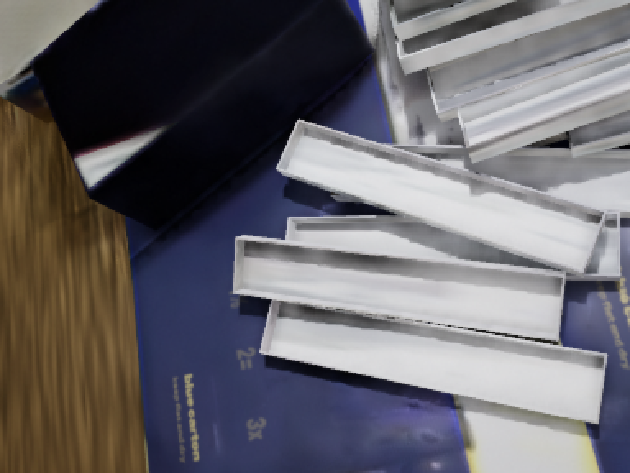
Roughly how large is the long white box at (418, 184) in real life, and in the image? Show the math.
Actual span ≈ 30.6 cm
Endpoints: (287, 141), (596, 244)
Span in pixels = sqrt((596 - 287)^2 + (244 - 141)^2) = 326 px
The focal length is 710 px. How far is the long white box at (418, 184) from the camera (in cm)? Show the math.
Depth = focal length * actual span / span in pixels = 710 * 30.6 / 326 = 66.6 cm
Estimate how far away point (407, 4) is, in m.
0.641
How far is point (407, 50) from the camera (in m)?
0.640
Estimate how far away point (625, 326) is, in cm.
57.6
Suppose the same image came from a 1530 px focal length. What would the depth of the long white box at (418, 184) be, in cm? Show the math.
Depth = focal length * actual span / span in pixels = 1530 * 30.6 / 326 = 143.6 cm
